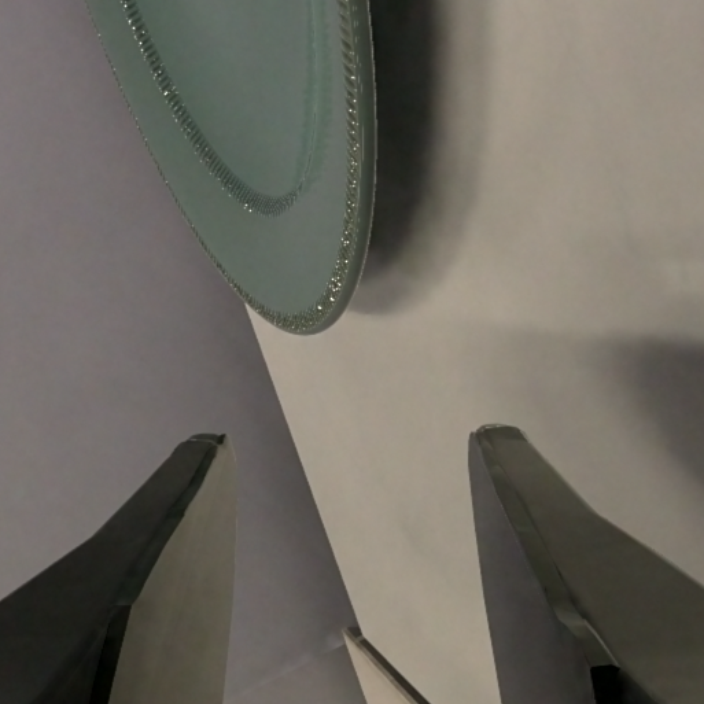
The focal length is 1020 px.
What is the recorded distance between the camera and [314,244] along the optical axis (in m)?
0.210

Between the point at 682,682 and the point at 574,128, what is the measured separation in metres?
0.094

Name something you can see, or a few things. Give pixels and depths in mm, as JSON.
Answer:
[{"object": "teal green plate", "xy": [198, 74], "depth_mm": 289}]

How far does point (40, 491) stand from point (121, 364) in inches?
2.22

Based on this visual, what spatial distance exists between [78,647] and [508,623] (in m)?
0.052

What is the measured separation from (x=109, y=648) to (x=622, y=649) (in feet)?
0.135

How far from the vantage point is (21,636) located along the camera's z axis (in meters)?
0.083

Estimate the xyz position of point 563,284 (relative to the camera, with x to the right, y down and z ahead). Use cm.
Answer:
(3.4, -1.1, 16.4)

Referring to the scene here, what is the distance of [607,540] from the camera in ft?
0.322

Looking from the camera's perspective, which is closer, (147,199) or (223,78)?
(223,78)

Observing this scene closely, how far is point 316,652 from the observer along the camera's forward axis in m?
0.434

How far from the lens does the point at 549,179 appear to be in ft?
0.510

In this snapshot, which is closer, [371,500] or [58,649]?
[58,649]

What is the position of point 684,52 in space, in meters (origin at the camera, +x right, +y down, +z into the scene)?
(0.039, -0.035, 0.118)

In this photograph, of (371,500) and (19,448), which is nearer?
(371,500)

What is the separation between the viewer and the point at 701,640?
7.6cm

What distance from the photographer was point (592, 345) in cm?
16.3

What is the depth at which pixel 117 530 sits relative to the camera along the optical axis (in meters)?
0.105
